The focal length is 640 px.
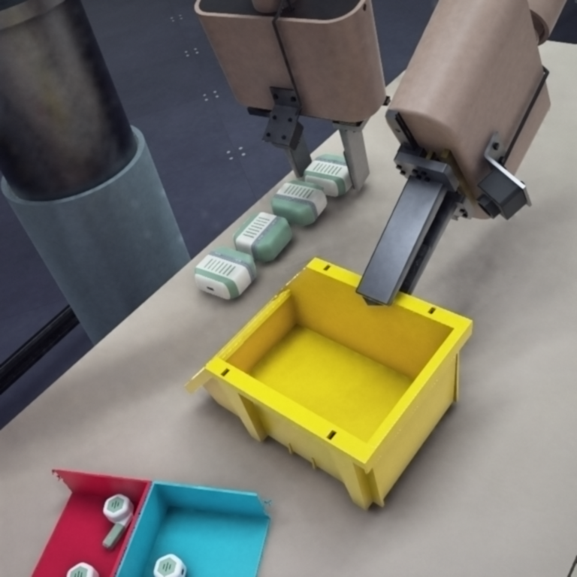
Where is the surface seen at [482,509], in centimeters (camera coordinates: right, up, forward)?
(11.6, -13.2, 38.2)

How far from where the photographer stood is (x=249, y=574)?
0.377 meters

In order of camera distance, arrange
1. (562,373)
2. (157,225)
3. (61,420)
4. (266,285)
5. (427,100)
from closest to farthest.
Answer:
(427,100) < (562,373) < (61,420) < (266,285) < (157,225)

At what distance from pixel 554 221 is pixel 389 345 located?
0.706 ft

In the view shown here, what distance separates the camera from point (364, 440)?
0.425m

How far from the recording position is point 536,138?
0.642 metres

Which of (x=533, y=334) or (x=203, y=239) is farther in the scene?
(x=203, y=239)

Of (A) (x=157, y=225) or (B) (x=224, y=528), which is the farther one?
(A) (x=157, y=225)

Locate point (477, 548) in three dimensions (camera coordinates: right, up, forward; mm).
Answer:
(109, -149, 366)

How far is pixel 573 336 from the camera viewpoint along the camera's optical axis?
460mm

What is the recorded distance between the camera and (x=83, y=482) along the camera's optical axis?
423 mm

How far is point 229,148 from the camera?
2.310m

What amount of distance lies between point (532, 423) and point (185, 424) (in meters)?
0.241

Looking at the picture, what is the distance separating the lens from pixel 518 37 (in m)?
0.385

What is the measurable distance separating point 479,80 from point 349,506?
26.9 centimetres

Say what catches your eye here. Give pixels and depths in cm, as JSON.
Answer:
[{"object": "yellow bin", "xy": [376, 379], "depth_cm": 45.8}, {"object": "earbud", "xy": [119, 509], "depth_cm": 40.9}, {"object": "closed case", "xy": [301, 205], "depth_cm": 59.5}]

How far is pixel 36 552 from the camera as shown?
0.414 m

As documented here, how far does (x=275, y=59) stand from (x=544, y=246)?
0.270m
